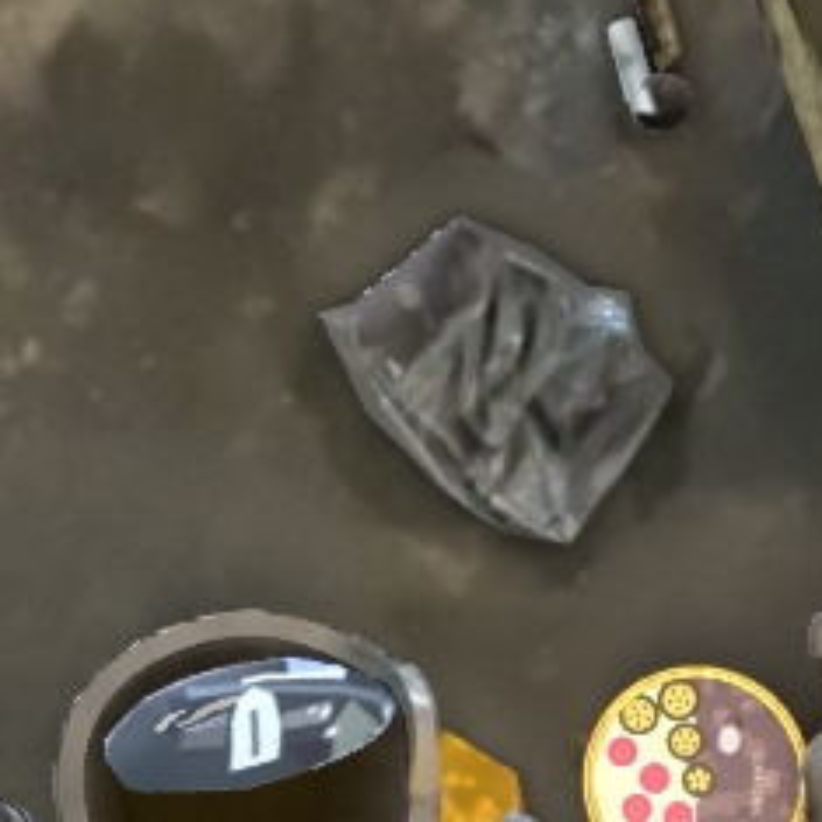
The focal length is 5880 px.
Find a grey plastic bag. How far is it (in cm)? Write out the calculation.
Position in the image: (480, 414)
Edges: (381, 280), (630, 461)
Size in the image = √((630 − 381)² + (461 − 280)²) = 308 px
Physical size ≈ 23.7 cm
Distance from the camera = focal length × physical size / size in the image = 5880 × 23.7 / 308 = 452.5 cm
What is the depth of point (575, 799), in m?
4.468
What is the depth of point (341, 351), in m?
4.510
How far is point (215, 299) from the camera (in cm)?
453.6
